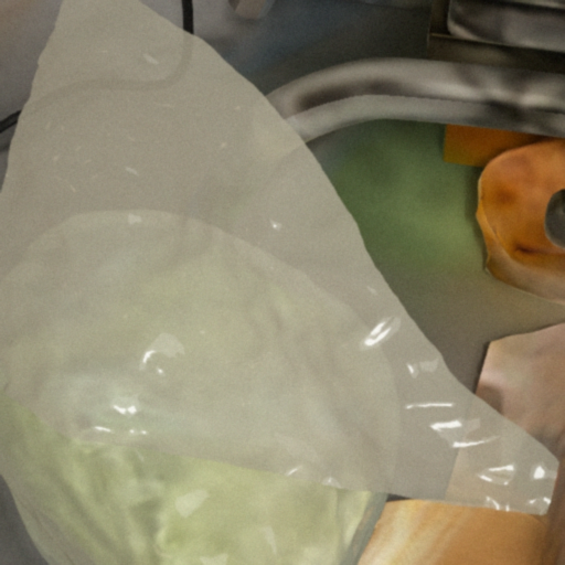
Seen from the camera, of the point at 481,33 and the point at 269,57 the further one is the point at 269,57.
Of the point at 388,221 and the point at 459,13, nearest the camera position is the point at 459,13.
In camera coordinates, the point at 198,30 has a depth of 127 cm.
distance from the point at 481,33 to the point at 269,57 is roughly 29 cm
The distance from the camera to the point at 196,8 is 128 cm.
